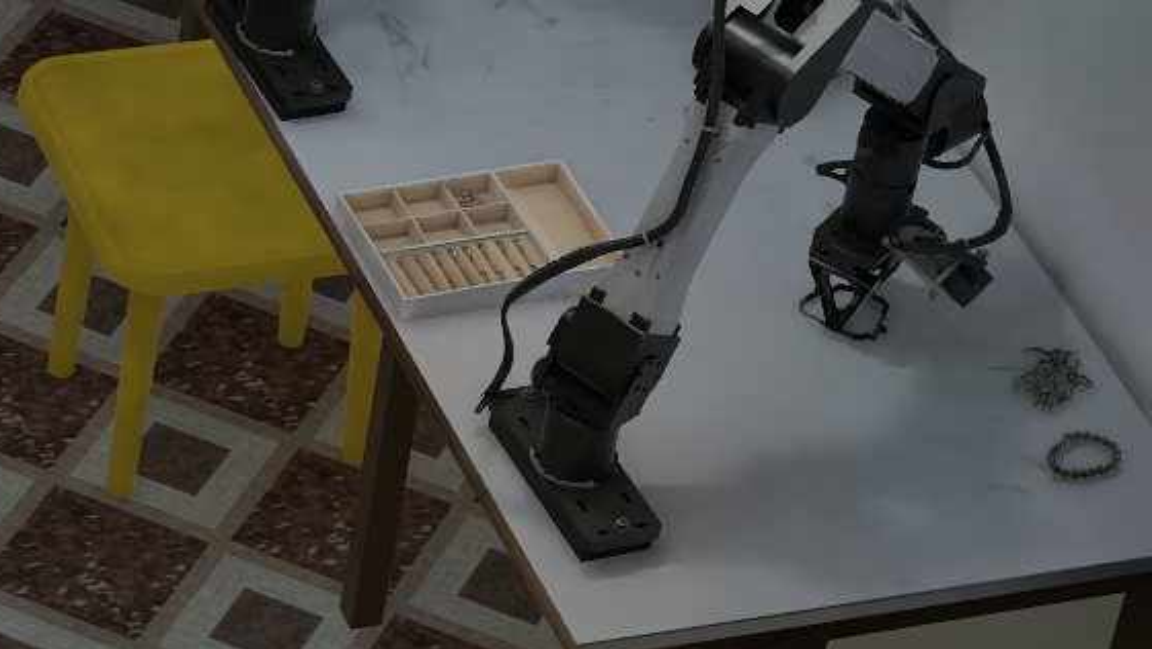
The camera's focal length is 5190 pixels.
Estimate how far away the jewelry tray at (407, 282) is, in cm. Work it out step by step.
Physical size ≈ 22.1 cm
Opposite edges: (361, 259), (601, 221)
Size in pixels = √((601 - 361)² + (259 - 221)²) = 243 px
Depth = focal length · physical size / size in pixels = 5190 · 22.1 / 243 = 472.0 cm
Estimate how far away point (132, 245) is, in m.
5.101
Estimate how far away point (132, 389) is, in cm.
524.7
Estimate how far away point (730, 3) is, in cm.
413.6
